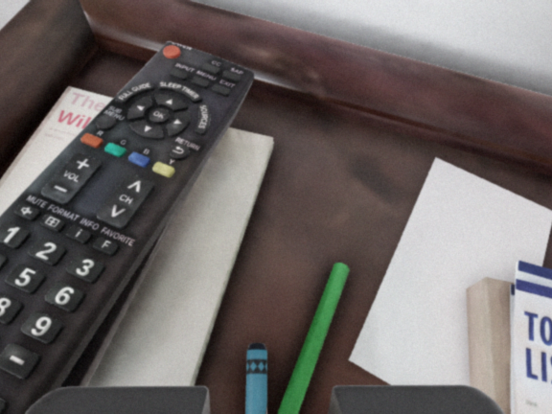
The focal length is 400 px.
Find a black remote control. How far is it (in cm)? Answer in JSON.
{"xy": [32, 273], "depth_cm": 13.0}
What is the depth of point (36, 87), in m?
0.22
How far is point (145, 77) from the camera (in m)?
0.19
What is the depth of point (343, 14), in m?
0.26
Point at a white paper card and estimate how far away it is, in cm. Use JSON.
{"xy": [491, 237], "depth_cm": 21.1}
